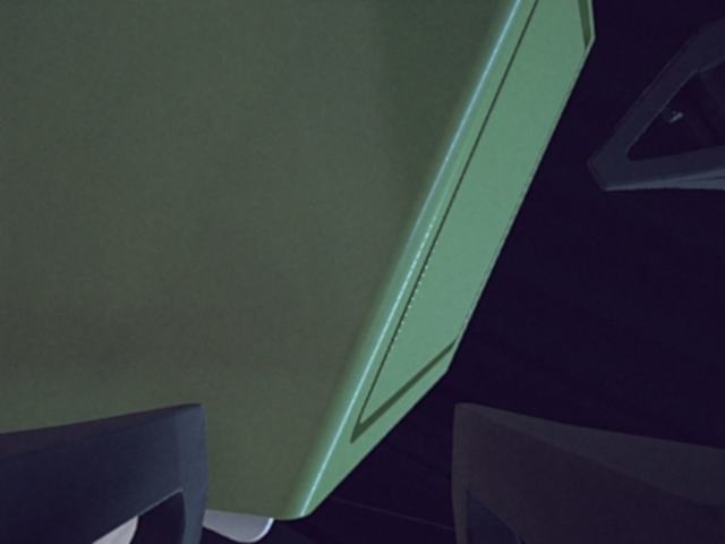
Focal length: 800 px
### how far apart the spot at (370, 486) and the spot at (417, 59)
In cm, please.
The Euclidean distance from the spot at (370, 486) to the spot at (417, 59) measures 173.1 cm.

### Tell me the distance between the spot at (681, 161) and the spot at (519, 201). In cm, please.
The actual distance between the spot at (681, 161) and the spot at (519, 201) is close to 12.1 cm.

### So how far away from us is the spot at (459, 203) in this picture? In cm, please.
The distance between the lens and the spot at (459, 203) is 15.6 cm.

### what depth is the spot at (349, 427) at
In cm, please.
The depth of the spot at (349, 427) is 15.2 cm.

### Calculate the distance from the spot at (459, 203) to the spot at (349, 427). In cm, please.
The vector from the spot at (459, 203) to the spot at (349, 427) has a length of 4.8 cm.

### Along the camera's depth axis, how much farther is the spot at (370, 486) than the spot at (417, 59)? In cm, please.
Seen from the camera, the spot at (370, 486) lies further off than the spot at (417, 59) by about 165.1 cm.

